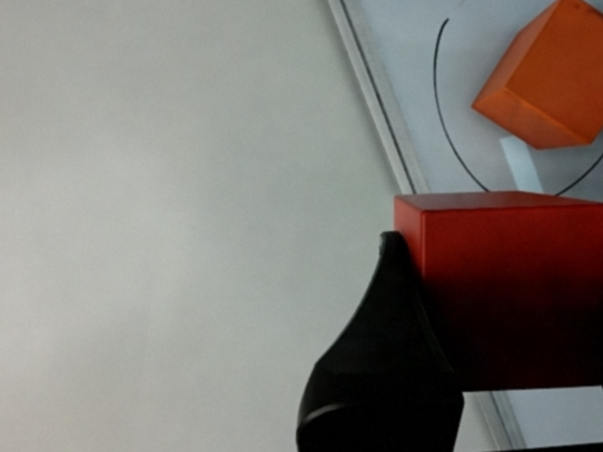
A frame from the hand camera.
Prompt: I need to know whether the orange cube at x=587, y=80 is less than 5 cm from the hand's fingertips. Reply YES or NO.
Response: NO

